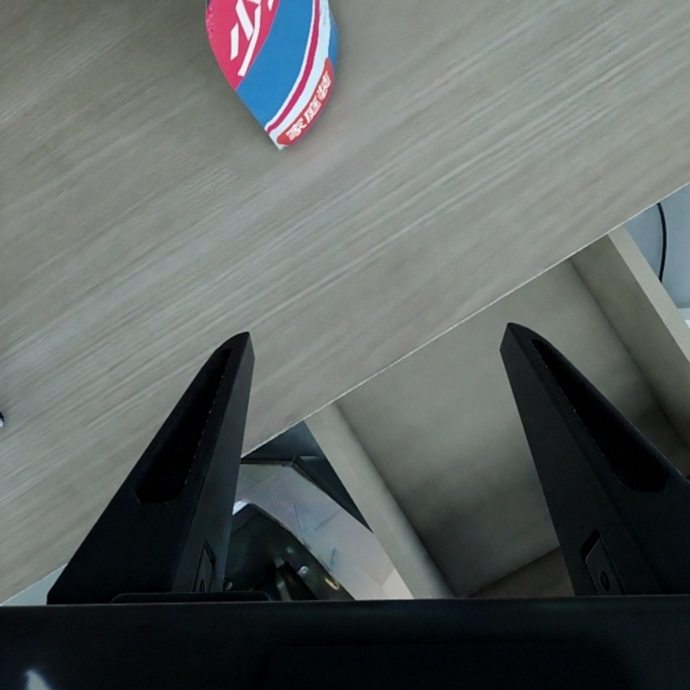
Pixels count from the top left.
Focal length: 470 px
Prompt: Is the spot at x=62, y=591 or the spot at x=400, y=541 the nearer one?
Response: spot at x=62, y=591

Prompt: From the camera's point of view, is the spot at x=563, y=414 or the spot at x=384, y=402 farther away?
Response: spot at x=384, y=402

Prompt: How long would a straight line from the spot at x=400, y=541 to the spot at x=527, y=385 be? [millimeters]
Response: 279

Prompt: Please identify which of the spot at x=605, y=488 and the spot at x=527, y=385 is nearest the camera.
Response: spot at x=605, y=488

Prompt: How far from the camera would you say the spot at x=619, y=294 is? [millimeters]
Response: 353

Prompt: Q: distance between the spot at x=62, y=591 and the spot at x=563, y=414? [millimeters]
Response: 86

